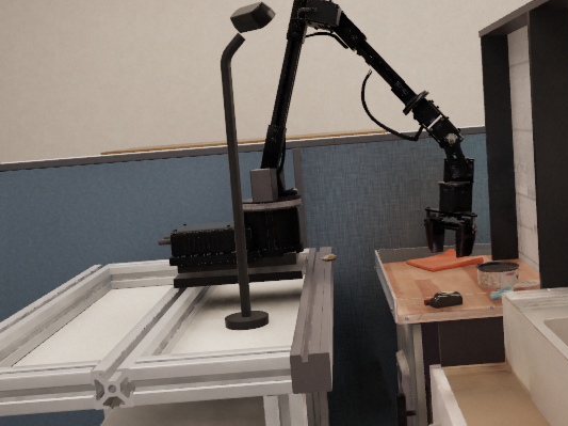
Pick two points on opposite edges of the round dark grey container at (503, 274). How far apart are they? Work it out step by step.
Physical size: about 6.4 cm
Endpoints: (477, 274), (518, 274)
Apparent size = 518 - 477 = 41 px
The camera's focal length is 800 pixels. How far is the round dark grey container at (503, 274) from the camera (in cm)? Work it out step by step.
Distance = focal length * physical size / apparent size = 800 * 6.4 / 41 = 124.9 cm
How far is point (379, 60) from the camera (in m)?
1.17
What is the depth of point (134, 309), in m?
1.24
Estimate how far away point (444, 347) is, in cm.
112.0
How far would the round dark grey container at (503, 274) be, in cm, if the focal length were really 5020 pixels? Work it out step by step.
Distance = focal length * physical size / apparent size = 5020 * 6.4 / 41 = 783.6 cm
